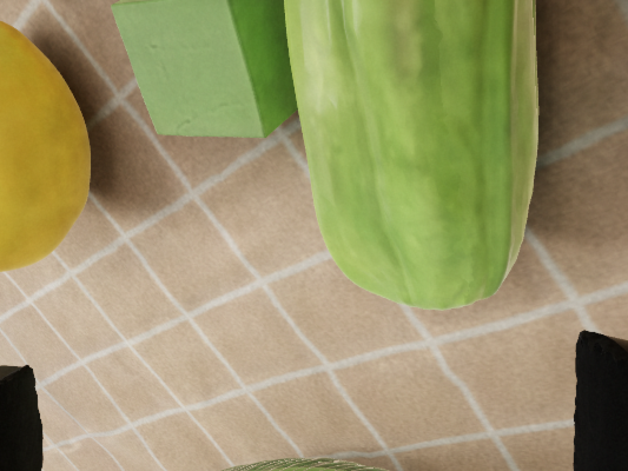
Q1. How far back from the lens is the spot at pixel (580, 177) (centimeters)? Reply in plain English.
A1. Along the camera's viewing axis, the spot at pixel (580, 177) is 16.9 cm out.

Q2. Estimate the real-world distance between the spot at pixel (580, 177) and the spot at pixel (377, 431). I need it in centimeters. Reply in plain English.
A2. The actual distance between the spot at pixel (580, 177) and the spot at pixel (377, 431) is close to 13.0 cm.

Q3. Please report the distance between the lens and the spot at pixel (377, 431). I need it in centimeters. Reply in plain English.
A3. From the viewpoint of this photo, the spot at pixel (377, 431) is 26.0 cm away.

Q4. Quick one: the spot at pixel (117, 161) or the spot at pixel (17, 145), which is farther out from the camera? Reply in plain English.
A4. Of the spot at pixel (17, 145) and the spot at pixel (117, 161), the one farther from the camera is the spot at pixel (117, 161).

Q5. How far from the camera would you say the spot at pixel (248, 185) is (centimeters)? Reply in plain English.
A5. In camera coordinates, the spot at pixel (248, 185) has a depth of 22.5 cm.

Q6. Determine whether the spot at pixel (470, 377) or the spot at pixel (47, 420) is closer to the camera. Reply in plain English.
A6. Of the spot at pixel (47, 420) and the spot at pixel (470, 377), the one nearer the lens is the spot at pixel (470, 377).

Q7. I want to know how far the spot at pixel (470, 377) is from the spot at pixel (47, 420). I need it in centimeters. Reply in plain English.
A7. A string stretched from the spot at pixel (470, 377) to the spot at pixel (47, 420) would measure 27.5 cm.

